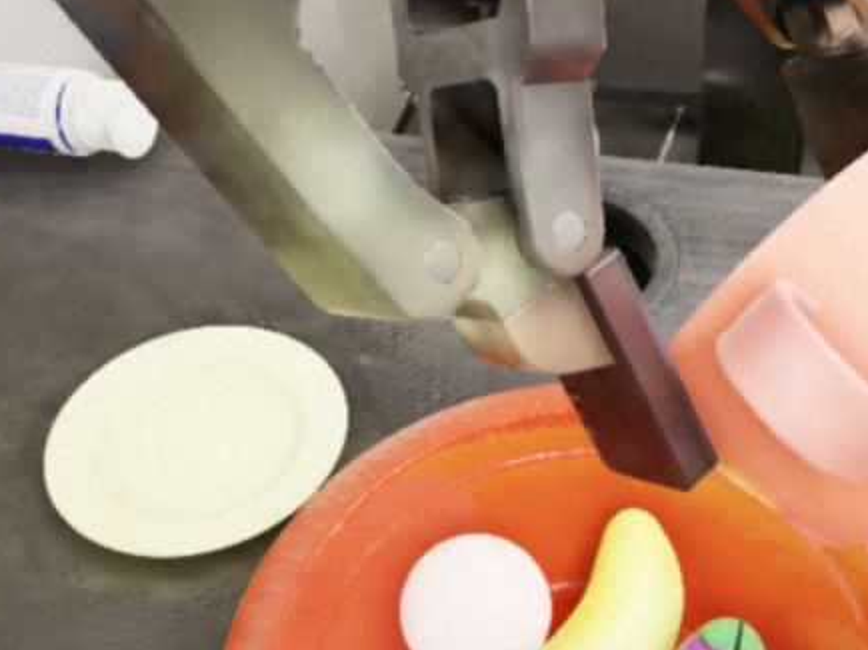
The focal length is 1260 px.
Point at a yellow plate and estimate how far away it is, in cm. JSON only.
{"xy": [187, 441], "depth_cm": 41.0}
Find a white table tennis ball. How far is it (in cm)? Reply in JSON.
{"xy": [465, 627], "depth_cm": 31.4}
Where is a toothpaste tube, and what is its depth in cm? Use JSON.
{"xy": [19, 115], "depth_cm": 49.0}
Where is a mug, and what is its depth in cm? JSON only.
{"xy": [837, 417], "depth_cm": 15.1}
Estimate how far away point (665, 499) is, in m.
0.36
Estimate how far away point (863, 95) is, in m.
0.20
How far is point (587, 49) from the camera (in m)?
0.15
